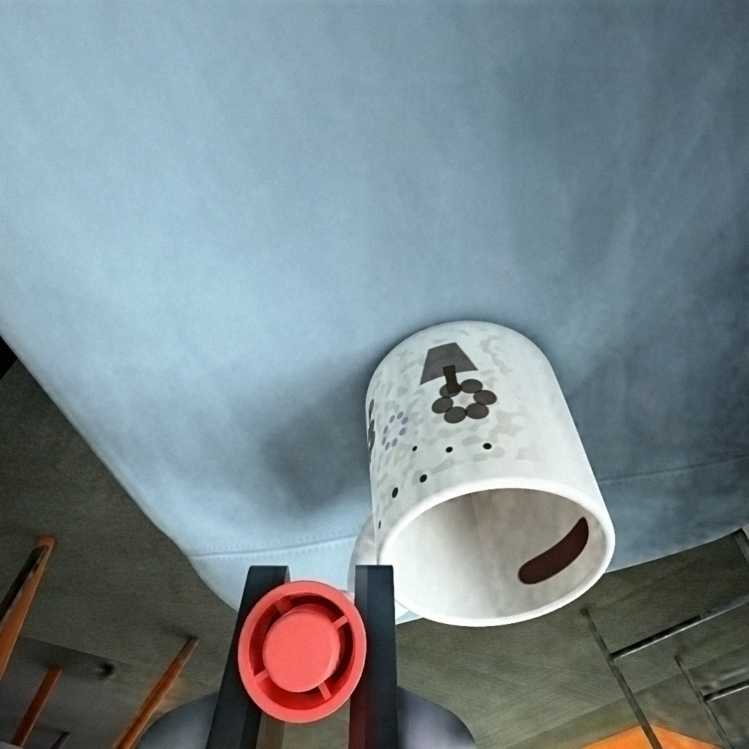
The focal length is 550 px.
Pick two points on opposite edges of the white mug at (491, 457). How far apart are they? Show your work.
True size: about 13.0 cm
Edge pixels: (474, 626), (505, 327)
Size in pixels = sqrt((505 - 474)^2 + (626 - 327)^2) = 301 px
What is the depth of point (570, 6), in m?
0.180
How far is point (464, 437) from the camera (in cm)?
19.9
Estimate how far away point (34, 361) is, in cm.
28.4
